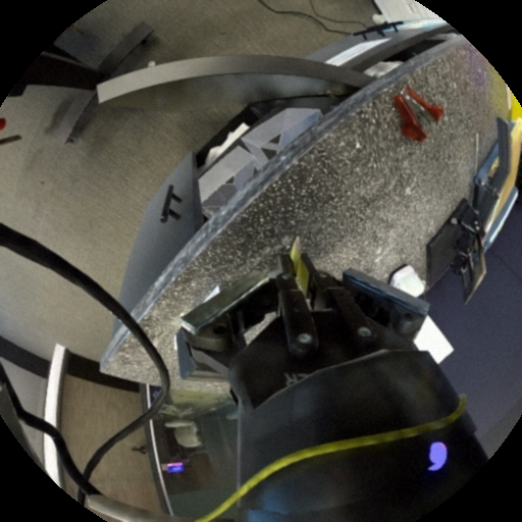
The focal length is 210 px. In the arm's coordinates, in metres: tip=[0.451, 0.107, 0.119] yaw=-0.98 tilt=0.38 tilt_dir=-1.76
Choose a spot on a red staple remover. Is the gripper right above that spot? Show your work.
Red staple remover: pixel (403, 101)
Spot straight below the gripper: (276, 238)
Error right in the image ≈ 0.119 m
Error up in the image ≈ 0.151 m
Image right, in the arm's axes = (cos(yaw), sin(yaw)) = (cos(-0.98), sin(-0.98)) = (0.557, -0.830)
Image up, in the arm's axes = (-sin(yaw), cos(yaw)) = (0.830, 0.557)
Move = error right × image right + error up × image up = 0.119 × (0.557, -0.830) + 0.151 × (0.830, 0.557) = (0.192, -0.015) m
New position = tip + move = (0.451, 0.107) + (0.192, -0.015) = (0.643, 0.092) m
Length of the move = √(0.192² + (-0.015)²) = 0.193 m
Lined up (within 0.02 m)? 0.193 ≥ 0.02, so no
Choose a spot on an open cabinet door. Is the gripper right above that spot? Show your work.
Open cabinet door: pixel (180, 74)
Spot straight below the gripper: (276, 238)
Error right in the image ≈ -0.074 m
Error up in the image ≈ 0.156 m
Image right, in the arm's axes = (cos(yaw), sin(yaw)) = (cos(-0.98), sin(-0.98)) = (0.557, -0.830)
Image up, in the arm's axes = (-sin(yaw), cos(yaw)) = (0.830, 0.557)
Move = error right × image right + error up × image up = -0.074 × (0.557, -0.830) + 0.156 × (0.830, 0.557) = (0.088, 0.148) m
New position = tip + move = (0.451, 0.107) + (0.088, 0.148) = (0.539, 0.255) m
Length of the move = √(0.088² + 0.148²) = 0.172 m
Lined up (within 0.02 m)? 0.172 ≥ 0.02, so no
